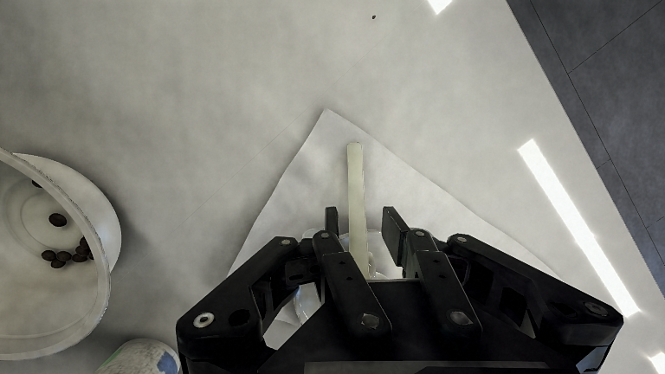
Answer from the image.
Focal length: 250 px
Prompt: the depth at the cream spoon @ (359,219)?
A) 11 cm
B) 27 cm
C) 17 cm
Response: C

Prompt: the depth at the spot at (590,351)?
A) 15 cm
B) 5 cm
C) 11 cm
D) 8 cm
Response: D

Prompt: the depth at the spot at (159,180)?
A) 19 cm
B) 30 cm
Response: A

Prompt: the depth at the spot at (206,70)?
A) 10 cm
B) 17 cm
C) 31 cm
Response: B

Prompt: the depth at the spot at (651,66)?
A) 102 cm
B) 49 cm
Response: A

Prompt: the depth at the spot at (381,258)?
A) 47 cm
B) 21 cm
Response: B

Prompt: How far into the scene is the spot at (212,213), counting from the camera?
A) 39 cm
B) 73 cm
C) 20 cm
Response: C

